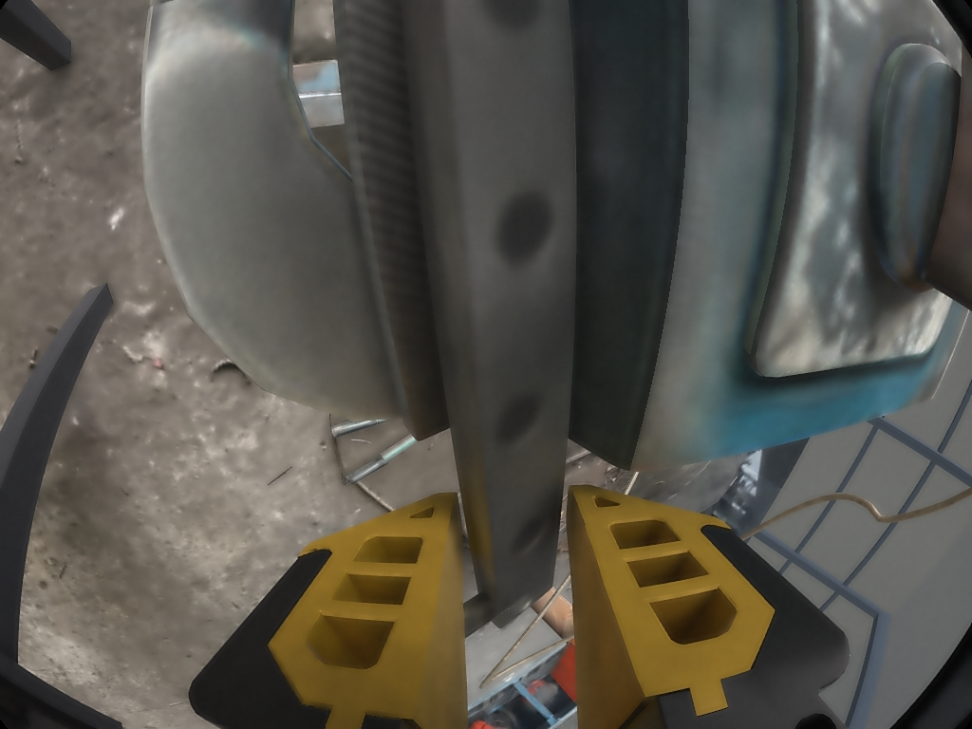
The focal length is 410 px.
<question>Along the line the hand is pointing, how far ahead of the fingertips does the thin beige cord near (534, 623) lie? A rough figure will do.</question>
<answer>14 centimetres</answer>
<question>How much should the claw move across and up or down to aim at the thin beige cord near (534, 623)? A rough figure will do.</question>
<answer>Right 5 centimetres, down 37 centimetres</answer>
